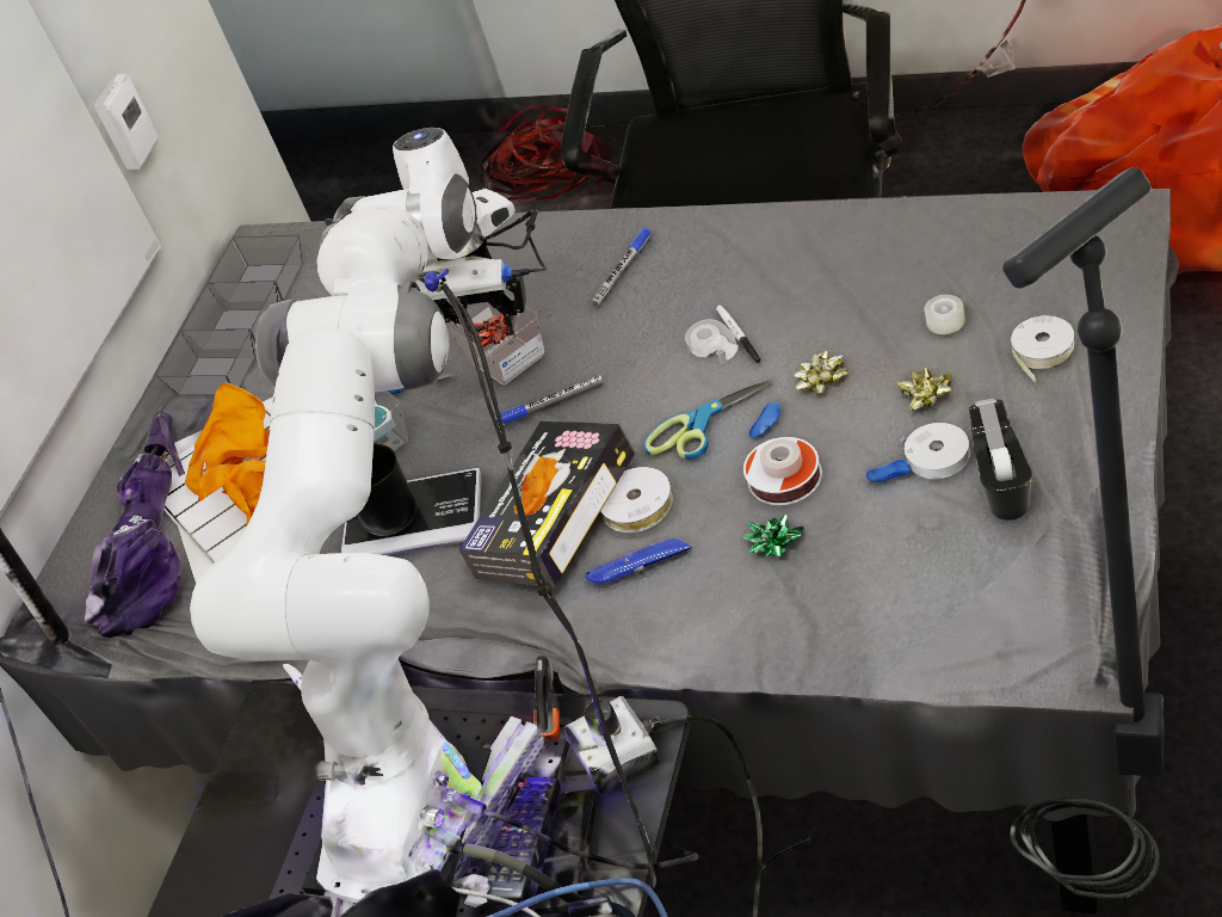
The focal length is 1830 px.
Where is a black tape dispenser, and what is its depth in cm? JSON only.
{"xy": [1000, 430], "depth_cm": 230.0}
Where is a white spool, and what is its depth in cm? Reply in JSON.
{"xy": [1035, 348], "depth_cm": 243.5}
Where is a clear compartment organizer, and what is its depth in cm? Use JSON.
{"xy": [215, 343], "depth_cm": 286.5}
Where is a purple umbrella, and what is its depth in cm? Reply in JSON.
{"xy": [137, 558], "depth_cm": 248.6}
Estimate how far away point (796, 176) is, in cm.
326.7
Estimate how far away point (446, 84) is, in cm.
435.7
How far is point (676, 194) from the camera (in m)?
3.329
